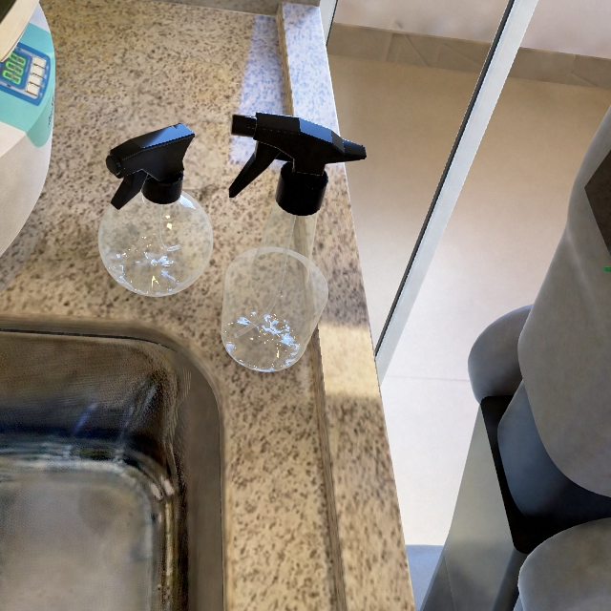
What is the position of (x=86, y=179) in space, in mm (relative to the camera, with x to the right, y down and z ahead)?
(-209, -121, 919)

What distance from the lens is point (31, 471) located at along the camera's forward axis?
0.91 m

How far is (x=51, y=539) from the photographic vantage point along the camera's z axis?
0.87m

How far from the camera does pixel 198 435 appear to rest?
0.86m

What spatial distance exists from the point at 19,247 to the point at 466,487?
47.8 cm

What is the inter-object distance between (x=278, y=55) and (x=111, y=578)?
2.006 feet

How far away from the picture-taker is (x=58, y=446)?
914mm

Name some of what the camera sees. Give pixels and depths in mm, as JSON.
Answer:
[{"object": "round clear spray bottle", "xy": [137, 239], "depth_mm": 778}]

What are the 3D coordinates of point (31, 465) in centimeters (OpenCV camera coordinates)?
(-25.9, 15.1, 90.7)

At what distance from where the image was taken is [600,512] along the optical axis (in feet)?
2.48

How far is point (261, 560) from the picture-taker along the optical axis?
691mm

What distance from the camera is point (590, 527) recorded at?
0.71m

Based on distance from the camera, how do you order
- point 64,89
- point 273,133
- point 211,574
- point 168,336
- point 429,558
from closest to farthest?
1. point 273,133
2. point 211,574
3. point 168,336
4. point 64,89
5. point 429,558

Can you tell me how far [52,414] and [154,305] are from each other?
0.519ft

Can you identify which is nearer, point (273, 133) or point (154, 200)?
point (273, 133)

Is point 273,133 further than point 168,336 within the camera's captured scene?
No

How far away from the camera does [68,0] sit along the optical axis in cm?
111.1

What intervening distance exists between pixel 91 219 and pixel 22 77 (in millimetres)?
161
